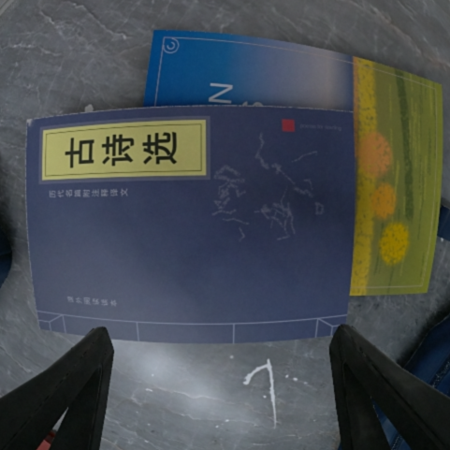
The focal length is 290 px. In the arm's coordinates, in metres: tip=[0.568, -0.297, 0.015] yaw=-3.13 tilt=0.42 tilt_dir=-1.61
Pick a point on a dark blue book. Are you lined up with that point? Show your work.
Dark blue book: pixel (150, 248)
Spot straight below the gripper: (218, 303)
Gap right in the picture ≈ -0.034 m
Gap up in the picture ≈ 0.028 m
Picture right, in the arm's axes = (cos(yaw), sin(yaw)) = (cos(-3.13), sin(-3.13)) = (-1.000, -0.012)
Picture up, in the arm's axes = (-sin(yaw), cos(yaw)) = (0.012, -1.000)
Move = gap right × picture right + gap up × picture up = -0.034 × (-1.000, -0.012) + 0.028 × (0.012, -1.000) = (0.034, -0.028) m
New position = tip + move = (0.568, -0.297) + (0.034, -0.028) = (0.602, -0.325) m
Distance to move = √(0.034² + (-0.028)²) = 0.044 m
Lined up (within 0.02 m)? 0.044 ≥ 0.02, so no
